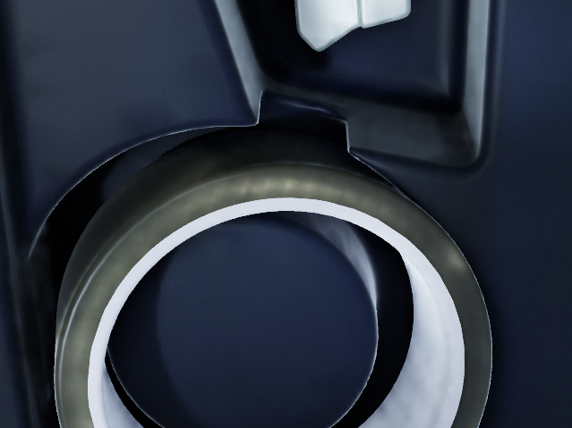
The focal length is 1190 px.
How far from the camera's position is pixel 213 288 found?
0.455ft

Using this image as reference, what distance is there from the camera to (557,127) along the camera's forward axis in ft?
0.421

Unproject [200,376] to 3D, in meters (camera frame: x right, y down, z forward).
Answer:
(-0.010, 0.020, 0.144)

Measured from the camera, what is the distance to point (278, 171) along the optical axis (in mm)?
128

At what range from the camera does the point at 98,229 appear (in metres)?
0.136

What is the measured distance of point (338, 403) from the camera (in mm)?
145

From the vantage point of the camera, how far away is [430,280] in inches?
5.30

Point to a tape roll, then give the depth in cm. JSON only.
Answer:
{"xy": [163, 205], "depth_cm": 12.7}

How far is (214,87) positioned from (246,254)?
0.021 m

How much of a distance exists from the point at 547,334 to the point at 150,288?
4.7 centimetres

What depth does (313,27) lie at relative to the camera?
13.6 centimetres

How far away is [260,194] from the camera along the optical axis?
5.05 inches

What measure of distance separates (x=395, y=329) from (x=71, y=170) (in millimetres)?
49

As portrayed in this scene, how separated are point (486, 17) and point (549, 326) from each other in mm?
38

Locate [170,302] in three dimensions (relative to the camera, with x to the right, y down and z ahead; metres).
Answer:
(-0.014, 0.010, 0.140)
